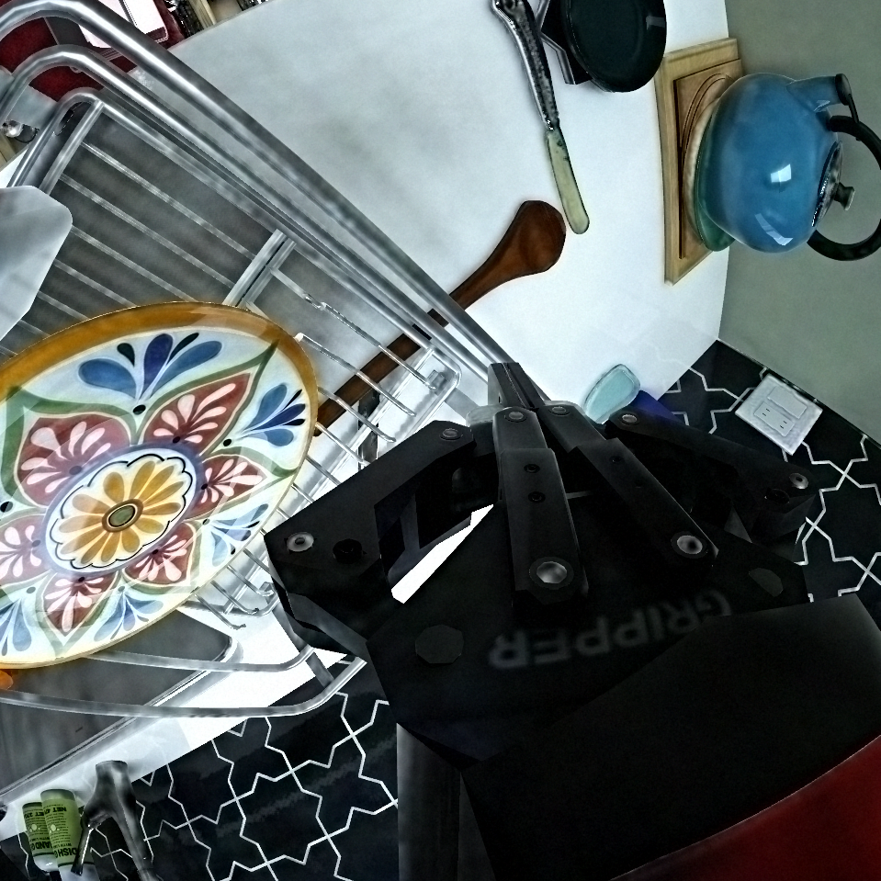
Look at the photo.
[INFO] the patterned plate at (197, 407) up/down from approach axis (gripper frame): 29 millimeters down
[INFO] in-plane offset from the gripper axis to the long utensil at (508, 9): 40 millimeters to the right; 199 millimeters up
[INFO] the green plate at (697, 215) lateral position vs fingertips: 282 millimeters to the right
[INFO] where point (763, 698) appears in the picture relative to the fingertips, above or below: below
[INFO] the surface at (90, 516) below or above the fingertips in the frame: below
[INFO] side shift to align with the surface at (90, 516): 193 millimeters to the left
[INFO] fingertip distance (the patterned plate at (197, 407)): 145 millimeters
